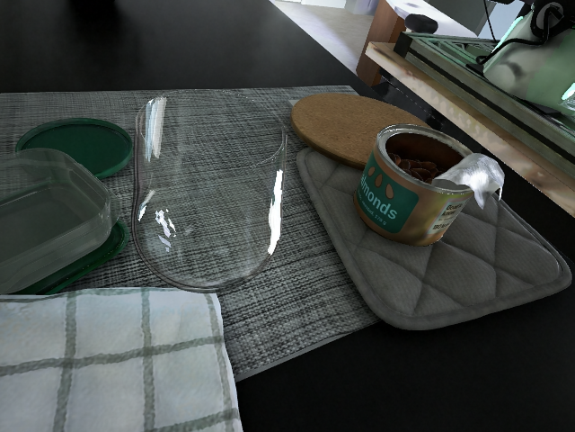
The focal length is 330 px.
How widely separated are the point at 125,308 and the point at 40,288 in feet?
0.176

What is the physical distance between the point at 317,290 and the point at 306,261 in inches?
1.00

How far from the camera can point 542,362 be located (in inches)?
9.21

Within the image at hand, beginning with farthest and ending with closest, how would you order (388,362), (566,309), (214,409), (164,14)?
1. (164,14)
2. (566,309)
3. (388,362)
4. (214,409)

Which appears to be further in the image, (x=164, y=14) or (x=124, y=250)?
(x=164, y=14)

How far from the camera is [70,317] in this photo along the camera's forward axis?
0.173 m

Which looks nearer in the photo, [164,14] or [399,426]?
[399,426]

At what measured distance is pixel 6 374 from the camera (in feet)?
0.485

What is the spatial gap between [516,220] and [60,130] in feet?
1.406

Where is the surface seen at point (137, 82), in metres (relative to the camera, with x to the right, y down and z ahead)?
(-0.176, -0.157, 0.389)

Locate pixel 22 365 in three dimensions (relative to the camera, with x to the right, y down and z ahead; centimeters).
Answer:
(-12.2, 6.9, 15.2)

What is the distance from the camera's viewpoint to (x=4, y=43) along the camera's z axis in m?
0.390

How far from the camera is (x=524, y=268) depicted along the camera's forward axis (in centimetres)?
27.4

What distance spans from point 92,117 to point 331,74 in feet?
1.157

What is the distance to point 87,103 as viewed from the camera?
0.336 m

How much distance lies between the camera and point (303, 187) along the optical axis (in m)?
0.313

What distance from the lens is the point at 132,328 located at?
18.0cm
